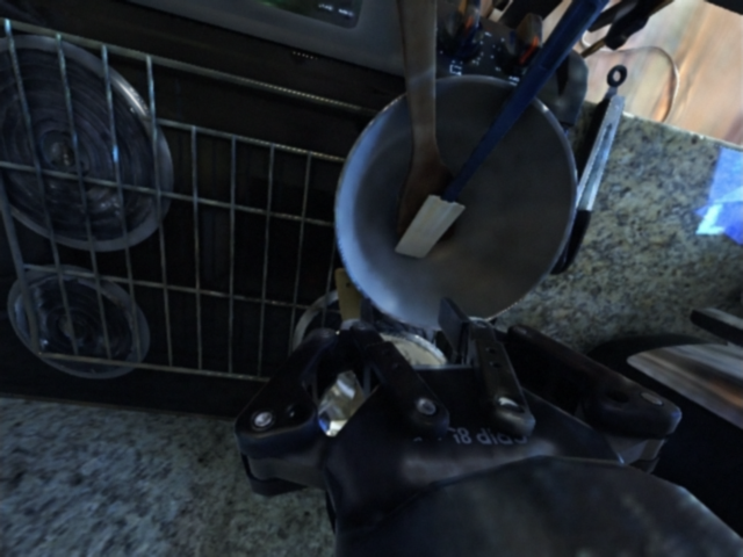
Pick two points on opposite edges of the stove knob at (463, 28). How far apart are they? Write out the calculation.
Actual size ≈ 5.2 cm
Endpoints: (442, 28), (484, 28)
Size in pixels = 484 - 442 = 42 px
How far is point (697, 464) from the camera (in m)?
0.27
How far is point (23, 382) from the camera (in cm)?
37.3
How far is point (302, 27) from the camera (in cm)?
26.4
